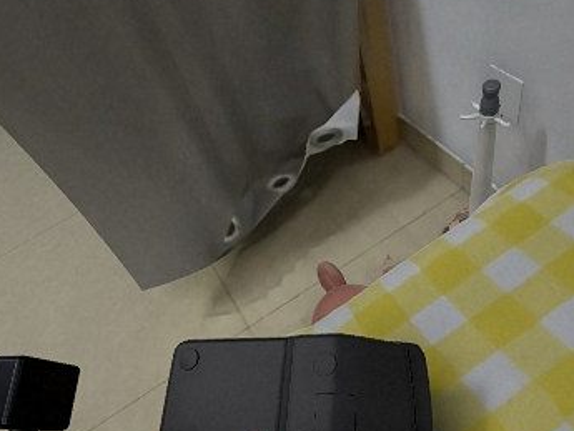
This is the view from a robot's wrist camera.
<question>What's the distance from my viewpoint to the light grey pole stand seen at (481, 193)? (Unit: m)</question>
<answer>The camera is 0.871 metres from the light grey pole stand seen at (481, 193).</answer>
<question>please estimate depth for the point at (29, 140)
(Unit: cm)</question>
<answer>Approximately 93.2 centimetres.</answer>
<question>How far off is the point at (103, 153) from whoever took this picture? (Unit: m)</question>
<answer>Maybe 0.960 metres.</answer>
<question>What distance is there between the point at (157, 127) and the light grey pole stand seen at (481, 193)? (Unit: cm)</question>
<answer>That's roughly 68.2 centimetres.</answer>
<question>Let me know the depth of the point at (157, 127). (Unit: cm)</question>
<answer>99.8 centimetres, roughly.</answer>
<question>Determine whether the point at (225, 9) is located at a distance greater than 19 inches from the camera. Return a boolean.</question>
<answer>true</answer>
